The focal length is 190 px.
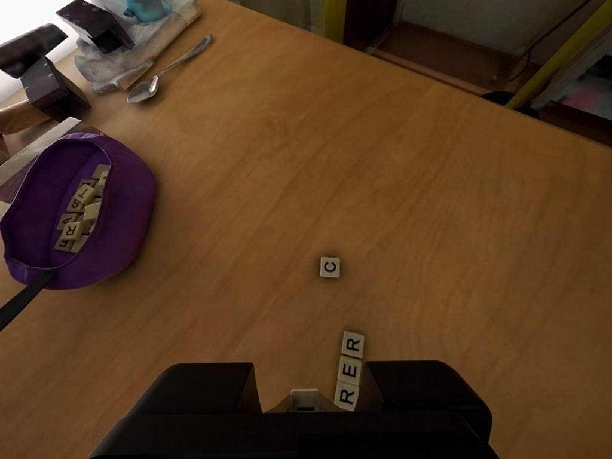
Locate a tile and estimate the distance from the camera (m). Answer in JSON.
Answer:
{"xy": [71, 229], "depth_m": 0.205}

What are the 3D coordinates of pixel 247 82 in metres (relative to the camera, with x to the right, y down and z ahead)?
(-0.090, -0.225, 0.296)

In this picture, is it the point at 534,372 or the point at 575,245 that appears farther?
the point at 575,245

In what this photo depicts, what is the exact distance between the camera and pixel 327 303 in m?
0.192

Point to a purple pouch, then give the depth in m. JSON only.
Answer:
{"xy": [25, 241], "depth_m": 0.199}

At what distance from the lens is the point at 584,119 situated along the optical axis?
3.473ft

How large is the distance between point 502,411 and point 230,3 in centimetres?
68.3

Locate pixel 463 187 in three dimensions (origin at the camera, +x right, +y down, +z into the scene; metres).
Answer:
(0.178, -0.048, 0.217)

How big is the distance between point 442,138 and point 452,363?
243 millimetres

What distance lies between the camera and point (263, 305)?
0.644 ft

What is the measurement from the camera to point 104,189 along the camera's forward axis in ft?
0.646

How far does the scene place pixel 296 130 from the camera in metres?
0.260

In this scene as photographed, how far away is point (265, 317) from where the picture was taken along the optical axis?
19.3 centimetres

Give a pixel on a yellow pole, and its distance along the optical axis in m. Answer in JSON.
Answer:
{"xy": [605, 9], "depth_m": 0.677}

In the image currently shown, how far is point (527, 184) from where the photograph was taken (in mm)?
212

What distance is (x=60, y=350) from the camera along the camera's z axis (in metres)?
0.199

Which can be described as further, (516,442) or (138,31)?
(138,31)

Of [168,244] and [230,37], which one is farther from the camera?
[230,37]

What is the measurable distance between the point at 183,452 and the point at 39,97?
1.505 feet

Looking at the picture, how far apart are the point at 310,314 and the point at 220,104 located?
0.315m
